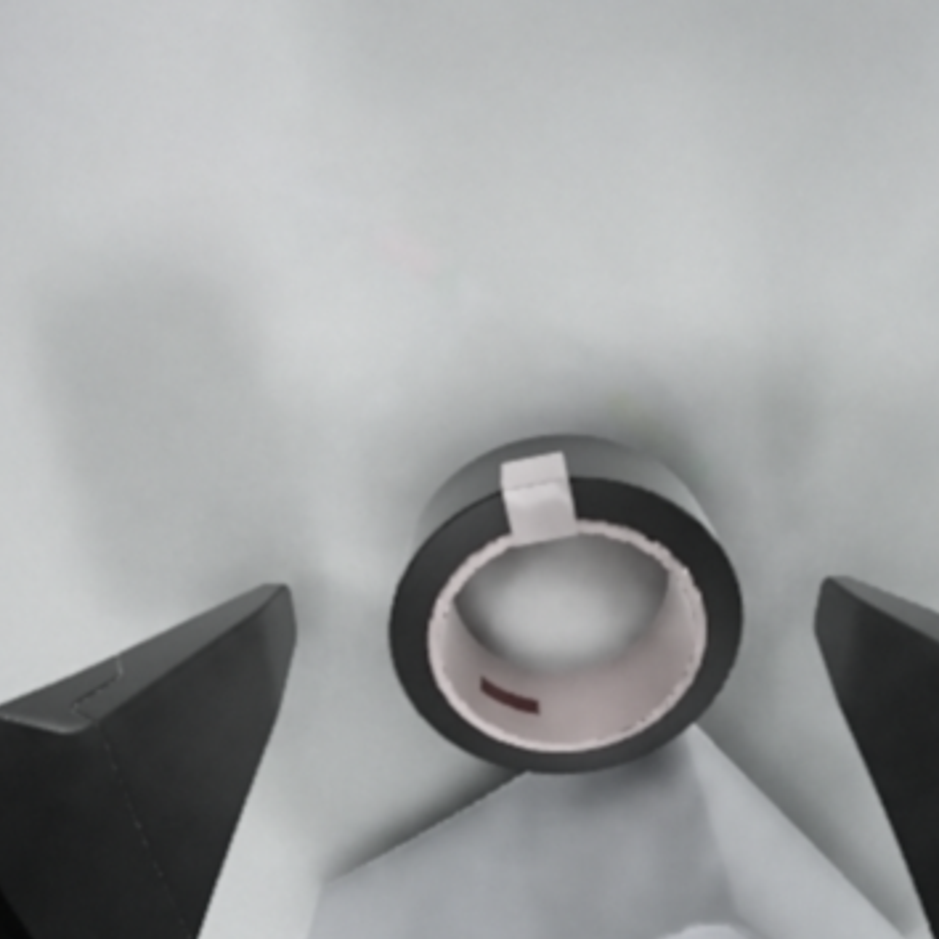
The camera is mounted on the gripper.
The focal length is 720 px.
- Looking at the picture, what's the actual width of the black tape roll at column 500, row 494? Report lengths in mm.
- 52 millimeters
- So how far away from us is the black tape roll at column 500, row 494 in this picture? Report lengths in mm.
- 95 millimeters
